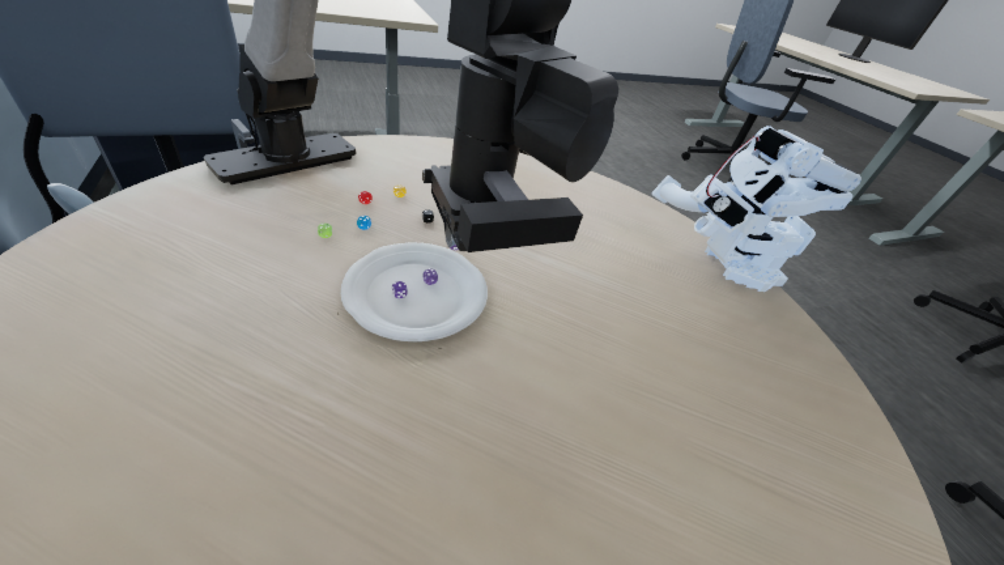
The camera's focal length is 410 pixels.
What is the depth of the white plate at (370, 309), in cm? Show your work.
Physical size ≈ 15.5 cm
Opposite edges: (341, 292), (487, 292)
Size in pixels = 487 − 341 = 146 px
Depth = focal length × physical size / size in pixels = 410 × 15.5 / 146 = 43.5 cm
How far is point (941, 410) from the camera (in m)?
1.489
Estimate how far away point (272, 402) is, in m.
0.346
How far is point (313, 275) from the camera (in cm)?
46.4
